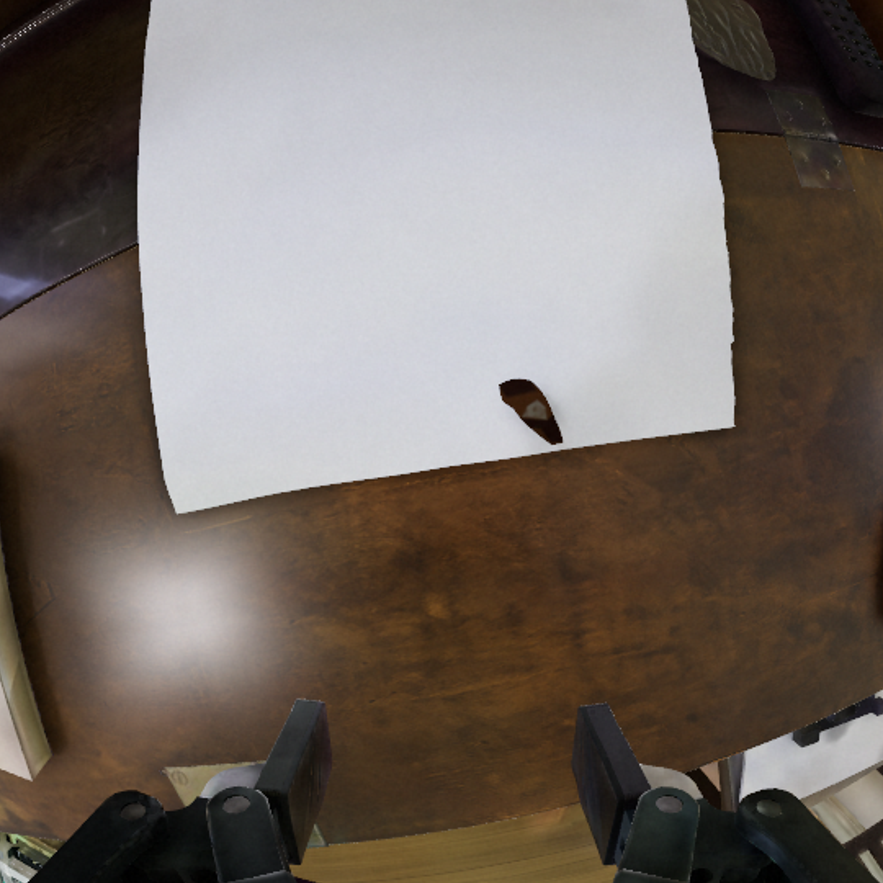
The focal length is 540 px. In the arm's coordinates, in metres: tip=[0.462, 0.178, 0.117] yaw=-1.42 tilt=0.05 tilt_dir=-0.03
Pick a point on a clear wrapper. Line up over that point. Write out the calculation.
Clear wrapper: at (718, 28)
Where the gripper would land: (448, 603)
Offset right in the image ≈ 0.143 m
Offset up in the image ≈ 0.307 m
Image right, in the arm's axes = (cos(yaw), sin(yaw)) = (cos(-1.42), sin(-1.42)) = (0.150, -0.989)
Image up, in the arm's axes = (-sin(yaw), cos(yaw)) = (0.989, 0.150)
Move = offset right × image right + offset up × image up = 0.143 × (0.150, -0.989) + 0.307 × (0.989, 0.150) = (0.325, -0.095) m
New position = tip + move = (0.462, 0.178) + (0.325, -0.095) = (0.787, 0.083) m
Length of the move = √(0.325² + (-0.095)²) = 0.339 m
Already lined up (within 0.02 m)? 0.339 ≥ 0.02, so no
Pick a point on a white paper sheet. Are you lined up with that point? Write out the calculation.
White paper sheet: at (339, 195)
Where the gripper would land: (448, 603)
Offset right in the image ≈ -0.047 m
Offset up in the image ≈ 0.178 m
Image right, in the arm's axes = (cos(yaw), sin(yaw)) = (cos(-1.42), sin(-1.42)) = (0.150, -0.989)
Image up, in the arm's axes = (-sin(yaw), cos(yaw)) = (0.989, 0.150)
Move = offset right × image right + offset up × image up = -0.047 × (0.150, -0.989) + 0.178 × (0.989, 0.150) = (0.169, 0.073) m
New position = tip + move = (0.462, 0.178) + (0.169, 0.073) = (0.631, 0.251) m
Length of the move = √(0.169² + 0.073²) = 0.184 m
Lined up (within 0.02 m)? 0.184 ≥ 0.02, so no
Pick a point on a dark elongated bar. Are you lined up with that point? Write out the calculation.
Dark elongated bar: at (856, 72)
Where the gripper would land: (448, 603)
Offset right in the image ≈ 0.225 m
Offset up in the image ≈ 0.297 m
Image right, in the arm's axes = (cos(yaw), sin(yaw)) = (cos(-1.42), sin(-1.42)) = (0.150, -0.989)
Image up, in the arm's axes = (-sin(yaw), cos(yaw)) = (0.989, 0.150)
Move = offset right × image right + offset up × image up = 0.225 × (0.150, -0.989) + 0.297 × (0.989, 0.150) = (0.327, -0.178) m
New position = tip + move = (0.462, 0.178) + (0.327, -0.178) = (0.789, 0.000) m
Length of the move = √(0.327² + (-0.178)²) = 0.372 m
Lined up (within 0.02 m)? 0.372 ≥ 0.02, so no
